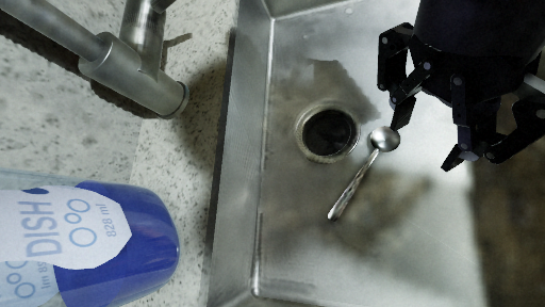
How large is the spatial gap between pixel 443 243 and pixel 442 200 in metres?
0.055

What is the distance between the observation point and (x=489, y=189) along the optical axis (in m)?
0.306

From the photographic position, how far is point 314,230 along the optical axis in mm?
362

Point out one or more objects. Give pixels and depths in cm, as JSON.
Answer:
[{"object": "sink faucet", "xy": [138, 7], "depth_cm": 27.0}, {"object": "tap spout", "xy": [29, 11], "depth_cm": 17.5}, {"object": "spoon", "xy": [389, 142], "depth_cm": 35.8}]

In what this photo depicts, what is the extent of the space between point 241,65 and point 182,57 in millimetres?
84

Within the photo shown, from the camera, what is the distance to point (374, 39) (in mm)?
416

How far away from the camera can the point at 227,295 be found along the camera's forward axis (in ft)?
0.974

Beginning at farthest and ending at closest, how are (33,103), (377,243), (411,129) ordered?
(411,129) > (377,243) > (33,103)

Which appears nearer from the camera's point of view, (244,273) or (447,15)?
(447,15)

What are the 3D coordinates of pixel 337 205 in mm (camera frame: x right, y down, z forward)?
(98, 77, 356)

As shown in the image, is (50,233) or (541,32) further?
(50,233)

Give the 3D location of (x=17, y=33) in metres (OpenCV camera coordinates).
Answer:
(-0.226, -0.106, 0.210)

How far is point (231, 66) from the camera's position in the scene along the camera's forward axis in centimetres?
32.9

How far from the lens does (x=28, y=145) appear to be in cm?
21.4

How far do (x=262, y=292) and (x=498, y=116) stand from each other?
1.371 feet

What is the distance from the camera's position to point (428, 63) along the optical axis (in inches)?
7.17

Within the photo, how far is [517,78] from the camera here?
14.5 centimetres

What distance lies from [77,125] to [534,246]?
0.533 m
